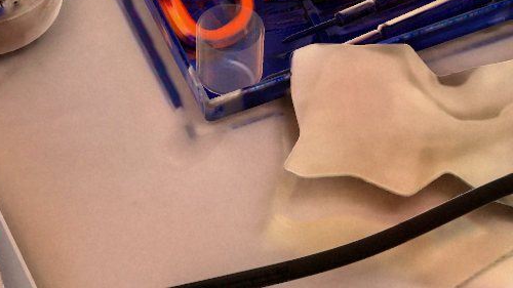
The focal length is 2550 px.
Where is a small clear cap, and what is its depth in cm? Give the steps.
Pixel: (228, 40)
Edges: (196, 49), (263, 49)
Span in the image = 263 - 196 = 67 px
Physical span: about 2.0 cm
Distance from the camera = focal length * physical span / span in the image = 2550 * 2.0 / 67 = 76.1 cm
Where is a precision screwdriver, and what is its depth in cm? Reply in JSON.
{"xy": [356, 11], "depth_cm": 77.1}
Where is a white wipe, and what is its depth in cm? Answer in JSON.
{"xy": [371, 89], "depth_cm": 74.8}
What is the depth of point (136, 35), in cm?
77.8
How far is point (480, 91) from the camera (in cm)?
75.5
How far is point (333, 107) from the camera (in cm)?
74.4
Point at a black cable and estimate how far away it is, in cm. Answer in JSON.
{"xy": [368, 247], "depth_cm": 69.9}
